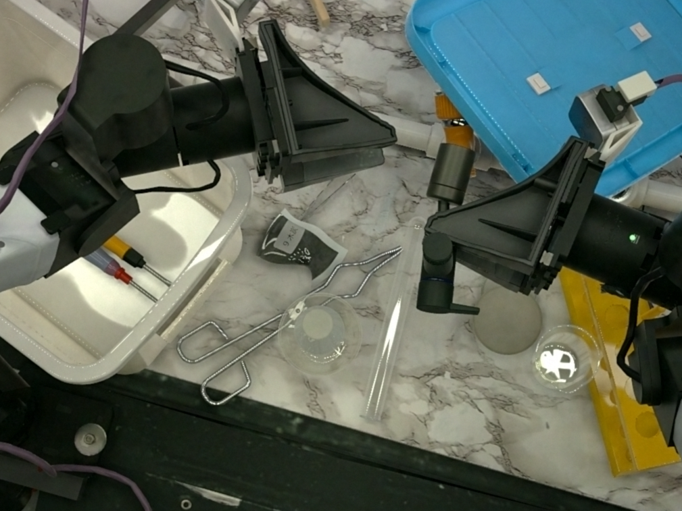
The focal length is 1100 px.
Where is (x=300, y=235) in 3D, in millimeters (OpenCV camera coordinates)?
(-39, -19, 1054)

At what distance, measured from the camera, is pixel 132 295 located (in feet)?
3.467

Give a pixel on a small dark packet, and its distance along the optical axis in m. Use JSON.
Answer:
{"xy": [275, 246], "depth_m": 1.050}

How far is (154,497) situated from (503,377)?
13.57 inches

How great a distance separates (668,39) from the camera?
107.1 cm

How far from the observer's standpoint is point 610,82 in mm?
1012

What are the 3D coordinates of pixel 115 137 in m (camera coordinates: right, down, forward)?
(-0.149, -0.078, 0.724)

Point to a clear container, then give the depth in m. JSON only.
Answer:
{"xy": [559, 368], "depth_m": 1.036}

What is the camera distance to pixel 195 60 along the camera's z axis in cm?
111.4

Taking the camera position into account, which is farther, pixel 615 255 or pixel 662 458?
pixel 662 458

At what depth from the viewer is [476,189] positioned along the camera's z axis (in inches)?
42.47

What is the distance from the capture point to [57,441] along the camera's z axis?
3.298 ft

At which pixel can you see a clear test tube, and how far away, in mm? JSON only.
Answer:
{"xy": [407, 282], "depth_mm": 1039}

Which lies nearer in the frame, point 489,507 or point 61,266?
point 61,266

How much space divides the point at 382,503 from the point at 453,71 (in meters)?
0.399

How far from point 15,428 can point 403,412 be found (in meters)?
0.351

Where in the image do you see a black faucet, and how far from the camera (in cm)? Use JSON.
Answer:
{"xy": [434, 260], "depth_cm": 72.5}

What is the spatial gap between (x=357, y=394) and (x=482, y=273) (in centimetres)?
27.7

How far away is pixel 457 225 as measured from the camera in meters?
0.768

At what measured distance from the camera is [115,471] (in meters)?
1.023
